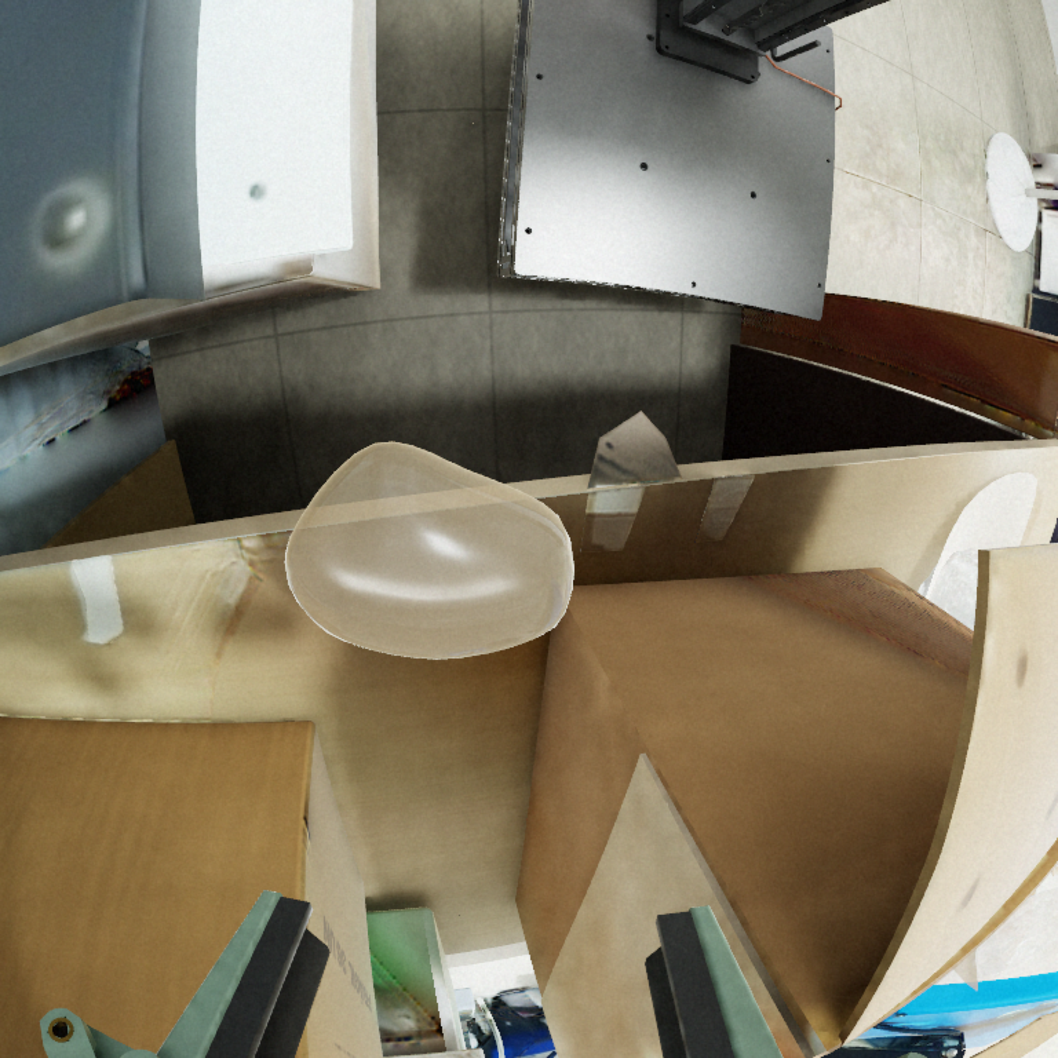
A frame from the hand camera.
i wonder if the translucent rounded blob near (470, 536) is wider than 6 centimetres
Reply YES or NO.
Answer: YES
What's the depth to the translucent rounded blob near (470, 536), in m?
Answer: 0.213 metres
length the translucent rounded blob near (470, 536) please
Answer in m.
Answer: 0.124 metres
